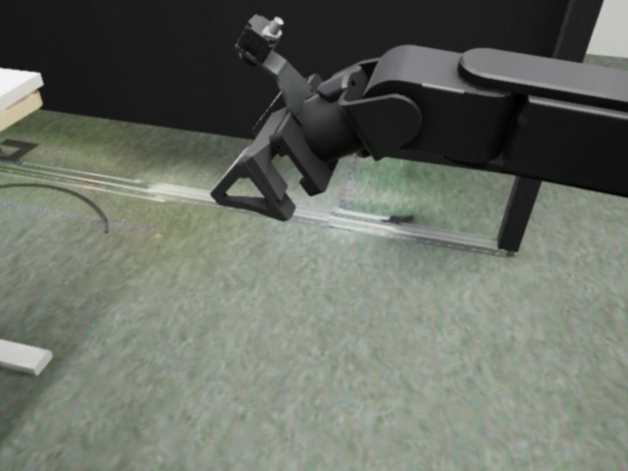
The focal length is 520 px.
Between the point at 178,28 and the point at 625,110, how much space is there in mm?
1444

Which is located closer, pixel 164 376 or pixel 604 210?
pixel 164 376

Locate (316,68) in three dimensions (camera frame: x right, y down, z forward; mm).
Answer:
(7, -485, 1515)

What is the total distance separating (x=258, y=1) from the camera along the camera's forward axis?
1.44 metres

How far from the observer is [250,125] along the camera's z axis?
1679 millimetres

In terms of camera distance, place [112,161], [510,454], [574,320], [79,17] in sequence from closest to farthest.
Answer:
[510,454]
[574,320]
[79,17]
[112,161]

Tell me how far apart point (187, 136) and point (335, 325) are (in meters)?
1.22

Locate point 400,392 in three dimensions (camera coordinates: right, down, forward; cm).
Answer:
(20.3, 36.8, 122.1)

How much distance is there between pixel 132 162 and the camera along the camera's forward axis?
2.04 m

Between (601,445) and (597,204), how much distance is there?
103.7cm

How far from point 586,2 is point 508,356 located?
0.85 metres

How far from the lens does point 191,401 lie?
1185 millimetres

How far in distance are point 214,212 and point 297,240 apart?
1.062ft

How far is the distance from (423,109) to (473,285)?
4.053 feet

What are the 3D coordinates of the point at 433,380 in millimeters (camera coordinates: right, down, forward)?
(286, 347, 1253)

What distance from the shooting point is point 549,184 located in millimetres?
1995

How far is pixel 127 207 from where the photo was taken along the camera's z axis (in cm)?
179.0

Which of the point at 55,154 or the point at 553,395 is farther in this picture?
the point at 55,154

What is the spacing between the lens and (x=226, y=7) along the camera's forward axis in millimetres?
1475

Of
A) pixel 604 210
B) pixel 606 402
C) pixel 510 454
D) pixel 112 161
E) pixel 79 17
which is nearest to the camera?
pixel 510 454

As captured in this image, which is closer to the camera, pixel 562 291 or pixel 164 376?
pixel 164 376

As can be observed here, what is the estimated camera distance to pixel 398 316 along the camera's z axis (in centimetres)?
141.8

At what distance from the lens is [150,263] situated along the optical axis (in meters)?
1.56
